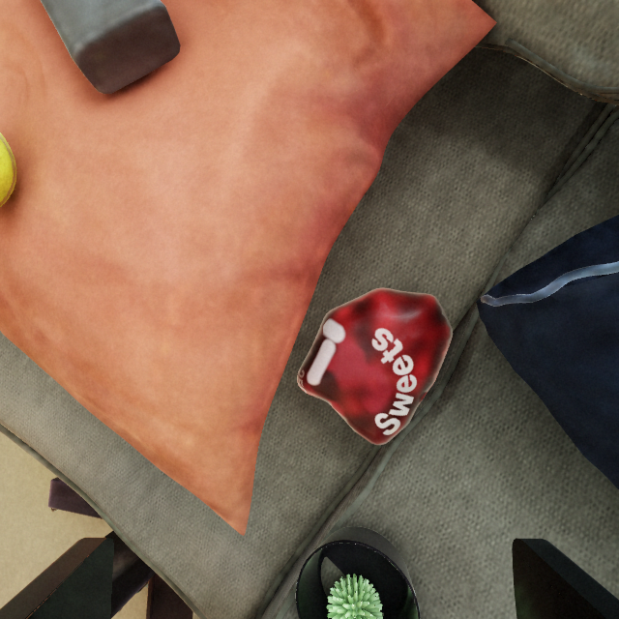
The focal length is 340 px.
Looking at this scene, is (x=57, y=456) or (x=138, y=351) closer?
(x=138, y=351)

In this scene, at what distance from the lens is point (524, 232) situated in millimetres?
285

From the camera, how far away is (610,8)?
0.593 feet

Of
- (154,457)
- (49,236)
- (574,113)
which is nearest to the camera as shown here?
(49,236)

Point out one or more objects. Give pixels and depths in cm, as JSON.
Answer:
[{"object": "green spiky ball", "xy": [350, 592], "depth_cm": 24.7}]

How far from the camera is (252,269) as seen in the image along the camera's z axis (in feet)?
0.563

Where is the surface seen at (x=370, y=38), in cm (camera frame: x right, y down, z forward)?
(3.5, -15.3, 19.3)

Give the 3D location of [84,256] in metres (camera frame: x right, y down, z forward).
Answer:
(-0.117, -0.027, 0.178)

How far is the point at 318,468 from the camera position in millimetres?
315

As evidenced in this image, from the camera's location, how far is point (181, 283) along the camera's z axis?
0.547 feet

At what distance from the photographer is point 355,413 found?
0.230 meters

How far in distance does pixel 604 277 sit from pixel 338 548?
0.265 m

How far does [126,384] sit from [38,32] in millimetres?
209

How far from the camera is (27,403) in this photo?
37.2 cm

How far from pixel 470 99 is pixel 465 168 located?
0.229 feet

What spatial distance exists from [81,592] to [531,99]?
394mm

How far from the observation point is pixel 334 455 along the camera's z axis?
313 millimetres

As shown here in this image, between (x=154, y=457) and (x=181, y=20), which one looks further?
(x=154, y=457)
